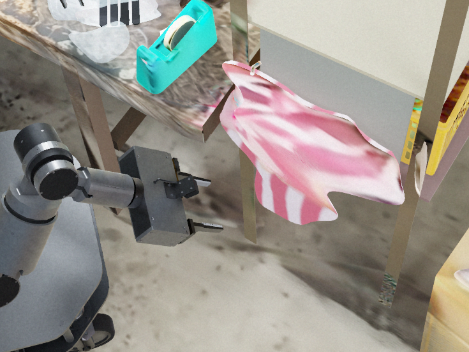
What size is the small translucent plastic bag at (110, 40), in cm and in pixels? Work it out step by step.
True size ≈ 11.1 cm
Edge pixels: (81, 49), (129, 36)
Size in pixels = √((129 − 81)² + (49 − 36)²) = 50 px
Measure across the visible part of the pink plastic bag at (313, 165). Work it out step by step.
True size ≈ 41.4 cm
Edge pixels: (220, 118), (388, 204)
Size in pixels = √((388 − 220)² + (204 − 118)²) = 189 px
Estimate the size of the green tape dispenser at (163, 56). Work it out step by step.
True size ≈ 21.9 cm
Edge pixels: (137, 81), (213, 12)
Size in pixels = √((213 − 137)² + (81 − 12)²) = 103 px
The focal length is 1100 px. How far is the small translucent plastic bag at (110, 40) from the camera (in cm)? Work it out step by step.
Distance from the camera = focal length × true size ÷ size in pixels = 1100 × 11.1 ÷ 50 = 244.2 cm
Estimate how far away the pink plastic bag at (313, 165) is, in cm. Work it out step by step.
Distance from the camera = focal length × true size ÷ size in pixels = 1100 × 41.4 ÷ 189 = 241.0 cm
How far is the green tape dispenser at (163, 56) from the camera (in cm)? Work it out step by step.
Distance from the camera = focal length × true size ÷ size in pixels = 1100 × 21.9 ÷ 103 = 233.9 cm
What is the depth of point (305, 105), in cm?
223.0
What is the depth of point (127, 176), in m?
1.634
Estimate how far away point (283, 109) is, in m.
2.241
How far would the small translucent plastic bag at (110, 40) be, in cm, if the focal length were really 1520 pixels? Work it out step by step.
Distance from the camera = focal length × true size ÷ size in pixels = 1520 × 11.1 ÷ 50 = 337.4 cm
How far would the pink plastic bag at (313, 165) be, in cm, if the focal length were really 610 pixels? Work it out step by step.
Distance from the camera = focal length × true size ÷ size in pixels = 610 × 41.4 ÷ 189 = 133.6 cm
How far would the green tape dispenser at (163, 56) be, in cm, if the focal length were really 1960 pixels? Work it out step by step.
Distance from the camera = focal length × true size ÷ size in pixels = 1960 × 21.9 ÷ 103 = 416.7 cm
